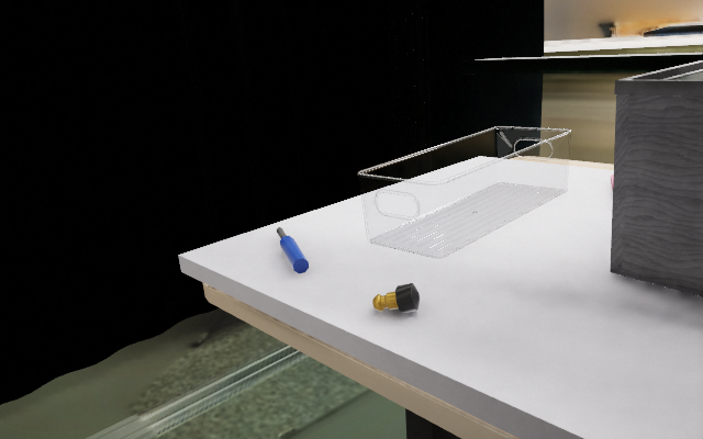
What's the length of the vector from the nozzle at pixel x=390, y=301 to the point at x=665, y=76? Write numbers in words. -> two hundred seventy-three millimetres
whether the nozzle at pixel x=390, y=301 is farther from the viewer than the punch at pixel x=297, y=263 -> no
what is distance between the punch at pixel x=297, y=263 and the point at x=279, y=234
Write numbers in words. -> ninety-five millimetres
